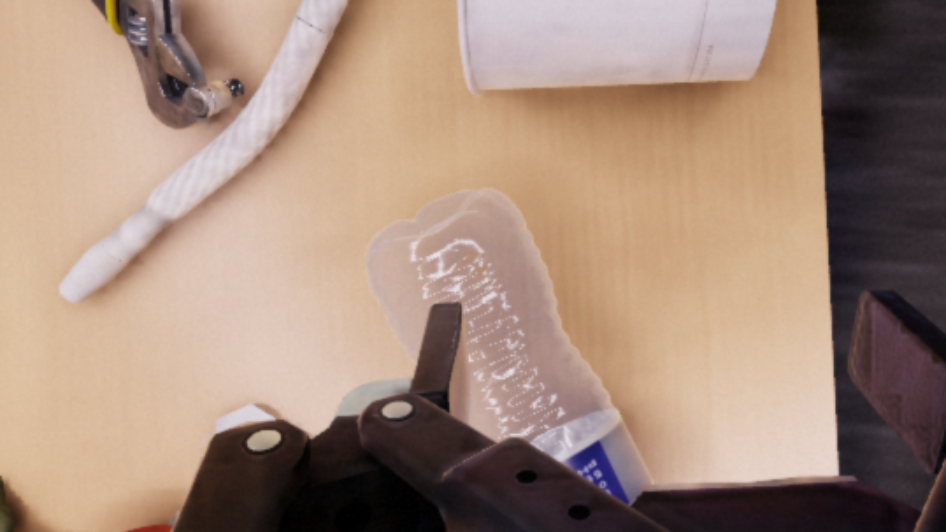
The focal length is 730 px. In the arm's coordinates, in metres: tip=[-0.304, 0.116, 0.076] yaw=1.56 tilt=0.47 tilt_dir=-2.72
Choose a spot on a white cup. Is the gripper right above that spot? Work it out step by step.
White cup: at (690, 0)
Spot straight below the gripper: (660, 290)
Gap right in the picture ≈ 0.013 m
Gap up in the picture ≈ 0.100 m
Picture right, in the arm's axes = (cos(yaw), sin(yaw)) = (cos(1.56), sin(1.56)) = (0.011, 1.000)
Picture up, in the arm's axes = (-sin(yaw), cos(yaw)) = (-1.000, 0.011)
Move = gap right · picture right + gap up · picture up = 0.013 · (0.011, 1.000) + 0.100 · (-1.000, 0.011) = (-0.100, 0.014) m
New position = tip + move = (-0.304, 0.116) + (-0.100, 0.014) = (-0.404, 0.130) m
Length of the move = √((-0.100)² + 0.014²) = 0.101 m
Lined up (within 0.02 m)? 0.101 ≥ 0.02, so no
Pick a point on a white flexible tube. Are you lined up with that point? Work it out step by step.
White flexible tube: at (204, 171)
Spot straight below the gripper: (660, 290)
Gap right in the picture ≈ -0.203 m
Gap up in the picture ≈ 0.060 m
Picture right, in the arm's axes = (cos(yaw), sin(yaw)) = (cos(1.56), sin(1.56)) = (0.011, 1.000)
Picture up, in the arm's axes = (-sin(yaw), cos(yaw)) = (-1.000, 0.011)
Move = gap right · picture right + gap up · picture up = -0.203 · (0.011, 1.000) + 0.060 · (-1.000, 0.011) = (-0.062, -0.202) m
New position = tip + move = (-0.304, 0.116) + (-0.062, -0.202) = (-0.366, -0.086) m
Length of the move = √((-0.062)² + (-0.202)²) = 0.211 m
Lined up (within 0.02 m)? 0.211 ≥ 0.02, so no
